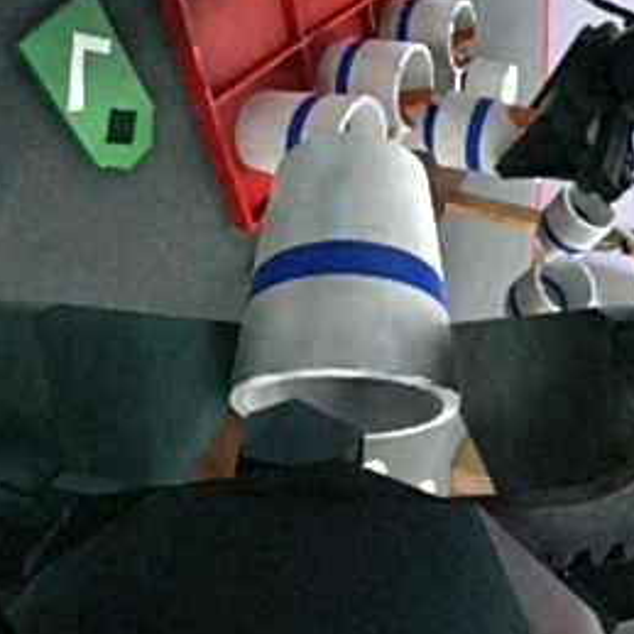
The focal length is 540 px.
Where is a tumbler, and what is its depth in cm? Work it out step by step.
Pixel: (339, 216)
Endpoints: (254, 266), (445, 297)
Apparent span = sqrt((445 - 254)^2 + (297 - 266)^2) = 193 px
Actual span: about 4.4 cm
Depth = focal length * actual span / apparent span = 540 * 4.4 / 193 = 12.3 cm
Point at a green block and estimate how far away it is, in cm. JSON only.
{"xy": [86, 67], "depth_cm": 18.6}
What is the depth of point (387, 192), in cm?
12.7
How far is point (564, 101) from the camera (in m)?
0.25
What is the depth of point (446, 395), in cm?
10.9
